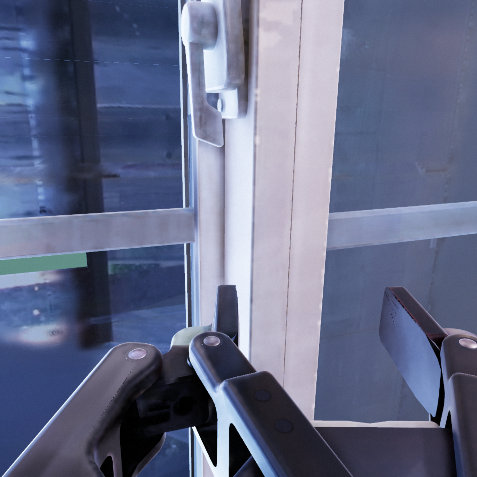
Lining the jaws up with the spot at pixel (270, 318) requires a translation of 1.3 centimetres to the left and 0.8 centimetres down.
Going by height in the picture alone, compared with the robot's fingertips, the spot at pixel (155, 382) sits lower.
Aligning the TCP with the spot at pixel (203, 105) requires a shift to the left.
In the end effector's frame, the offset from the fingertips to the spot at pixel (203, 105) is 3.7 centimetres to the left, 7.2 centimetres up and 1.3 centimetres forward.
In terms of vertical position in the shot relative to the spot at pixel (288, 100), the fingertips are further down.
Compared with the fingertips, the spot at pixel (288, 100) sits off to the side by 0.8 centimetres to the left.
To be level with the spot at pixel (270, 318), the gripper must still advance 0.6 centimetres.
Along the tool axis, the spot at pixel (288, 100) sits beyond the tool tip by 0.9 centimetres.
